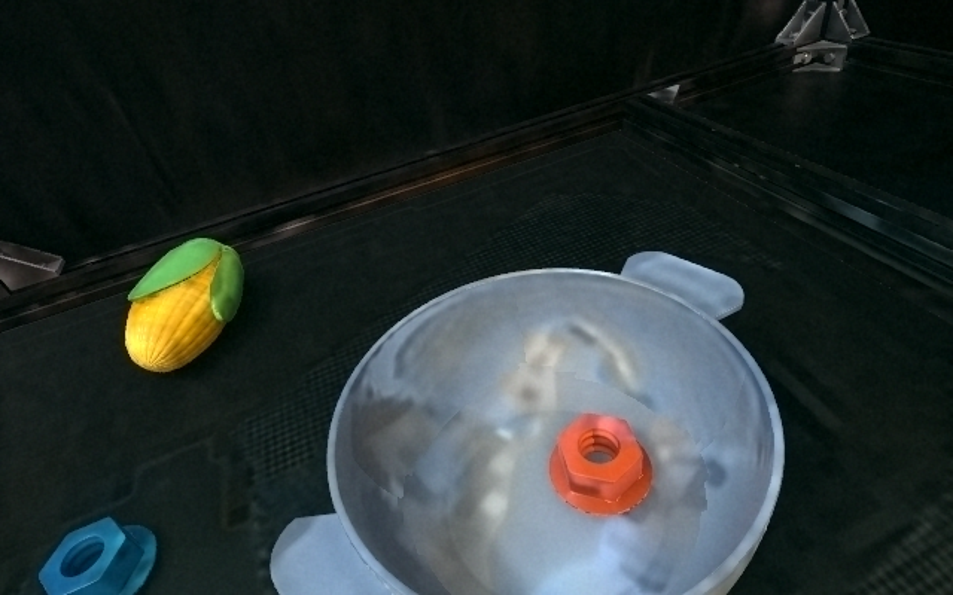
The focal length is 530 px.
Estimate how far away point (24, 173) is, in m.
0.292
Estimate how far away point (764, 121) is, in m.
0.361
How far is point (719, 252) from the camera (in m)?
0.259
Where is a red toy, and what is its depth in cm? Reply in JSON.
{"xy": [591, 484], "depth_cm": 16.1}
